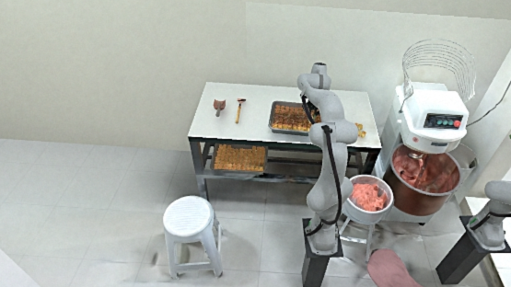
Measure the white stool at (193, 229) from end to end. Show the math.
Actual span ≈ 47.9 cm
Edge pixels: (191, 196), (196, 270)
Span in pixels = √((196 - 191)² + (270 - 196)²) = 74 px
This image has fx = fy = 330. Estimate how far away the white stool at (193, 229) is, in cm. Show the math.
Distance from the camera = focal length · actual span / span in pixels = 330 · 47.9 / 74 = 213.6 cm
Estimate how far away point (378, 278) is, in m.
2.26
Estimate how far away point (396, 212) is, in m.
2.47
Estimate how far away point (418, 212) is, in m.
2.22
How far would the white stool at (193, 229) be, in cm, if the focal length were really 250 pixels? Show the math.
Distance from the camera = focal length · actual span / span in pixels = 250 · 47.9 / 74 = 161.8 cm
